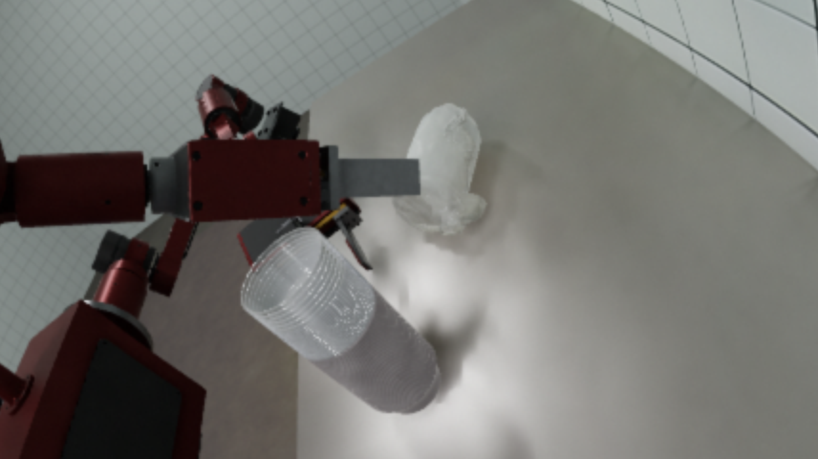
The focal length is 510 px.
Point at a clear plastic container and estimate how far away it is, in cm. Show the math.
Location: (279, 270)
Edge pixels: (245, 309), (321, 234)
Size in the image = sqrt((321 - 245)^2 + (309 - 234)^2) = 107 px
Actual size: about 10.7 cm
Distance = focal length * actual size / size in the image = 510 * 10.7 / 107 = 51.0 cm
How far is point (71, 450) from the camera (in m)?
0.511
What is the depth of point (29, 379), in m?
0.567
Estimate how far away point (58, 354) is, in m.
0.580
